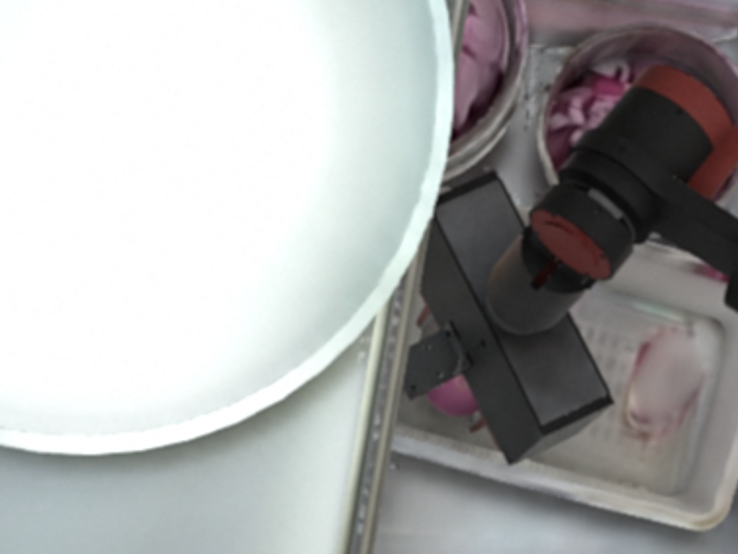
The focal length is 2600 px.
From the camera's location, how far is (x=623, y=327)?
155.6cm

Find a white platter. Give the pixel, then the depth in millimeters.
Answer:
(51, 18), 821 millimeters

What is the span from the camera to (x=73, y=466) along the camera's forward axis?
2.630 ft

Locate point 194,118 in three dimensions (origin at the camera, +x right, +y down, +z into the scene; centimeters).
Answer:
(-5.5, -5.0, 81.4)

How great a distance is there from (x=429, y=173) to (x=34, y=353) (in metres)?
0.134

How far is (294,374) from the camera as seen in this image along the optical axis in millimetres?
777

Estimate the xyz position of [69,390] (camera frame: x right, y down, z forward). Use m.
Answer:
(-0.091, 0.035, 0.795)

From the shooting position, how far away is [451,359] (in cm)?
142.8

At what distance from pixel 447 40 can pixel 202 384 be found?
129 mm

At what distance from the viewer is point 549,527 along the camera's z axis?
154.1 cm

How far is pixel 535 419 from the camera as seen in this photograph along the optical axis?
53.13 inches

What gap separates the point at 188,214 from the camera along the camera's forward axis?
80.9cm

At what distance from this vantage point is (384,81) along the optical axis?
0.808m

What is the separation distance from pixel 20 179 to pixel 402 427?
0.737 m
